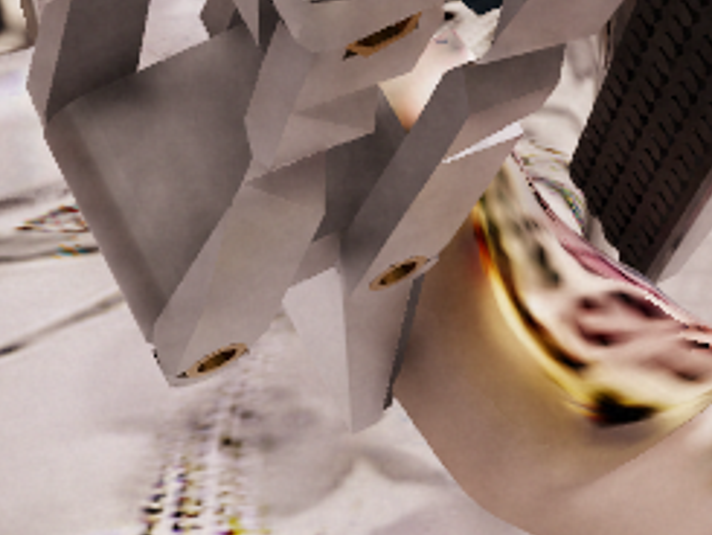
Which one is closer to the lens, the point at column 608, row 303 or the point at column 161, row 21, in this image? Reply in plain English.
Comparing the point at column 608, row 303 and the point at column 161, row 21, the smaller distance from the camera belongs to the point at column 608, row 303.
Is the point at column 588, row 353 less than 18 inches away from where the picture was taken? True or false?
true
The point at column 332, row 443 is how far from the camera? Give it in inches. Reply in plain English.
The range from the camera to the point at column 332, row 443 is 12.9 inches.
